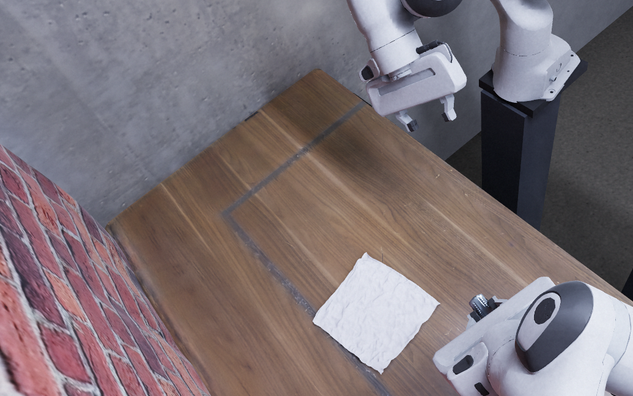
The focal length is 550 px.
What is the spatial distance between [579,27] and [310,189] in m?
1.718

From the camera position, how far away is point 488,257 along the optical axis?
116.3cm

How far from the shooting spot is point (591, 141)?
223.8 centimetres

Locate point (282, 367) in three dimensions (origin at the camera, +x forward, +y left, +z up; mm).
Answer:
(1148, 69, -350)

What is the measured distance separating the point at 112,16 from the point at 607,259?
5.865 ft

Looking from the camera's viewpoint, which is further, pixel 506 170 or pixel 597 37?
pixel 597 37

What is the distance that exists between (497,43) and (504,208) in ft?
3.634

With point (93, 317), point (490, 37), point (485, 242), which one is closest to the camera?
point (93, 317)

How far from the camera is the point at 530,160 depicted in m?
1.519

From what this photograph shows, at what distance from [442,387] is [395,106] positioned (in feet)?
1.761

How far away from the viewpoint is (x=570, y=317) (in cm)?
56.1

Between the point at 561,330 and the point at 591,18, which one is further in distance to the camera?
the point at 591,18

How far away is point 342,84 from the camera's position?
5.645ft

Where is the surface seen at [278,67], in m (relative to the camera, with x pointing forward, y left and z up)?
(1.531, 0.106, 0.365)

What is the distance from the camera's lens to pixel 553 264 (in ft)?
3.673

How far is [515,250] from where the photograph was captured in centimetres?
115.7

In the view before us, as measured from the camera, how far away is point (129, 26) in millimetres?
1217
